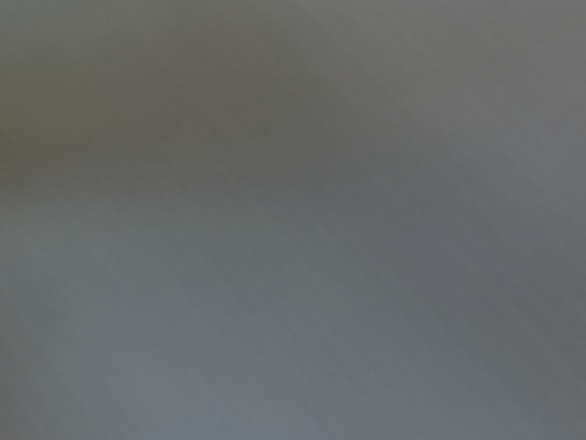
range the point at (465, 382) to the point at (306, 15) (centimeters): 12.8
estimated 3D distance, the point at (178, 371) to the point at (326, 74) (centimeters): 9.4
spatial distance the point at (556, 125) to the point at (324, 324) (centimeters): 8.1
